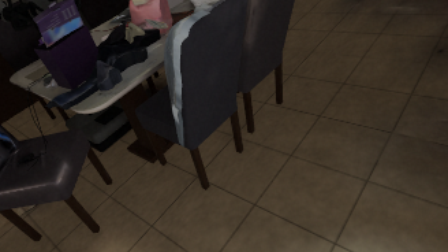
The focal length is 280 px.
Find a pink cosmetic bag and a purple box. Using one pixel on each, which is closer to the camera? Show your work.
Pink cosmetic bag: at (163, 11), depth ≈ 144.1 cm
Purple box: at (75, 49), depth ≈ 121.4 cm
Compare the depths: 121.4 < 144.1
Answer: purple box
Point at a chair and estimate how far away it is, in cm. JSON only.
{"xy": [19, 185], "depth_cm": 137.0}
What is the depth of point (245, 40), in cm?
144.9
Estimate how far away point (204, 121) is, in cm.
140.4
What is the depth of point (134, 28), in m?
1.364
